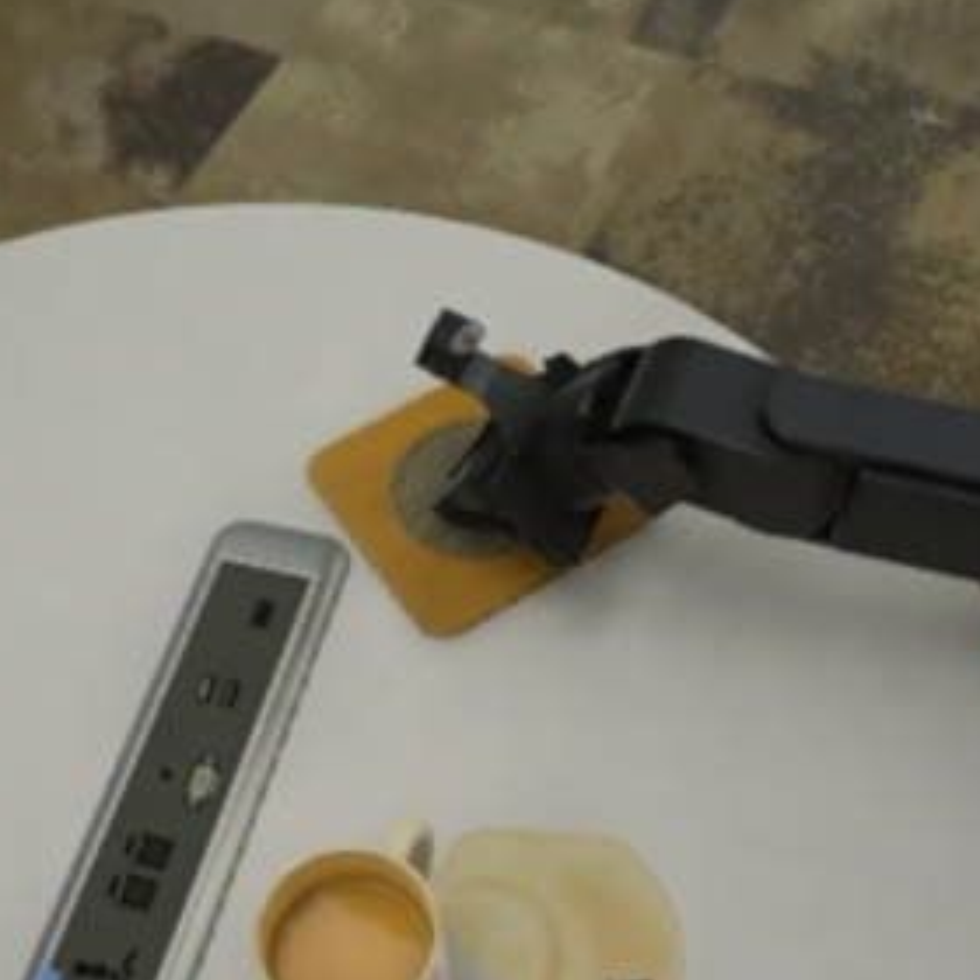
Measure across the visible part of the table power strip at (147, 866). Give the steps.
Actual span ~ 8.0 cm
Edge pixels: (84, 839), (223, 899)
Span in pixels = sqrt((223 - 84)**2 + (899 - 839)**2) = 151 px
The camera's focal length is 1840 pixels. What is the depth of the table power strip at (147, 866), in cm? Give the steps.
Distance from the camera = focal length * actual span / span in pixels = 1840 * 8.0 / 151 = 97.5 cm
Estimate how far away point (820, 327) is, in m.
2.050
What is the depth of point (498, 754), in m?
0.947
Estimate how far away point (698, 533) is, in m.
1.021
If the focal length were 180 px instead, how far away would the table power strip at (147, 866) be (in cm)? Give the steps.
Distance from the camera = focal length * actual span / span in pixels = 180 * 8.0 / 151 = 9.5 cm
